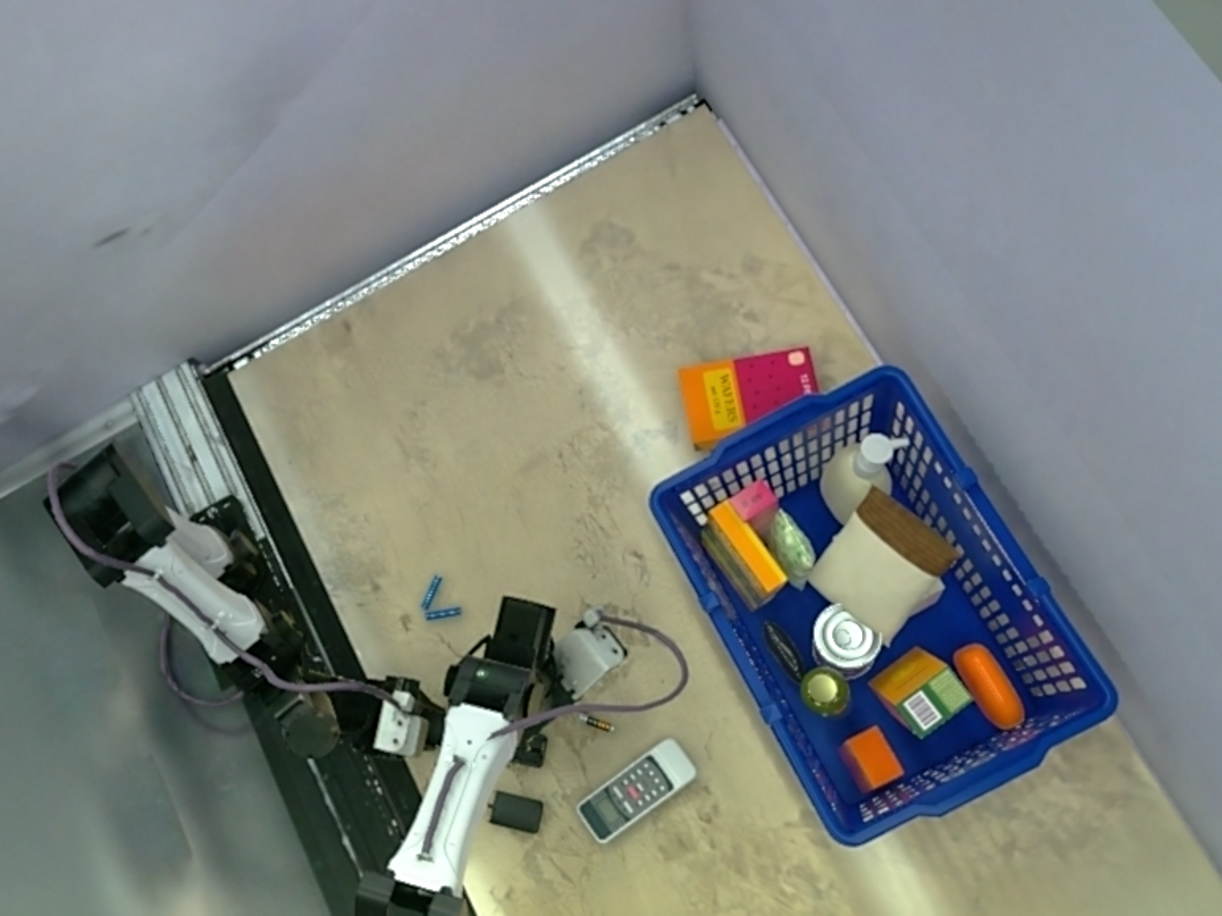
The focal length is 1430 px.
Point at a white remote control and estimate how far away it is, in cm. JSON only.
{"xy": [636, 778], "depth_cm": 157.1}
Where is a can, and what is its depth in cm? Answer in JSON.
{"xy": [840, 644], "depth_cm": 147.1}
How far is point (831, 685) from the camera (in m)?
1.385
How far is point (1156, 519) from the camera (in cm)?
110.0
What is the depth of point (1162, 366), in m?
0.946
